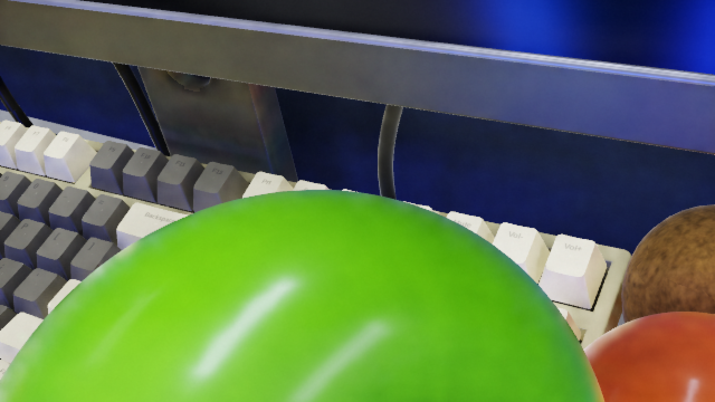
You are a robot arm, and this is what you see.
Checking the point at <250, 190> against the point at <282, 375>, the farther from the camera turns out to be the point at <250, 190>.
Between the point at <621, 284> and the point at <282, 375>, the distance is 21 centimetres.
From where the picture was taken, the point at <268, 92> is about 35 centimetres away.
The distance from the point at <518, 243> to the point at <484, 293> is 19 centimetres.
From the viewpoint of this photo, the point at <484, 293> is 9 centimetres away.
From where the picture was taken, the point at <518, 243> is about 28 centimetres away.
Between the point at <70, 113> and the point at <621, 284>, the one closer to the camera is the point at <621, 284>.
